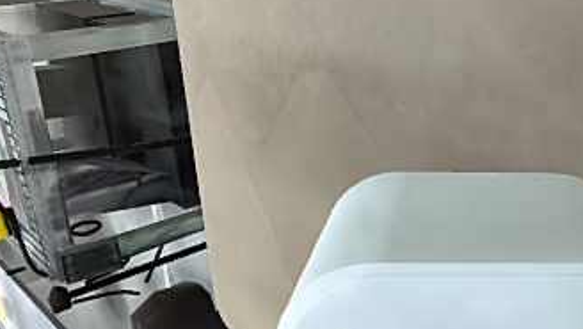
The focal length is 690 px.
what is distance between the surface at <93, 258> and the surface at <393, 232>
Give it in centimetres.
That's roughly 183.6 cm.
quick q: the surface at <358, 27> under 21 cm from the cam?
no
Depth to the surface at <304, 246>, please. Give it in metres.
It's 0.550 m away.
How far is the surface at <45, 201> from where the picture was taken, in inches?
Around 72.1 in.
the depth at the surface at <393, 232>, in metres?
Somewhere near 0.121 m.
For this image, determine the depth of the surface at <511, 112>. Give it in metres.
Approximately 0.343 m.
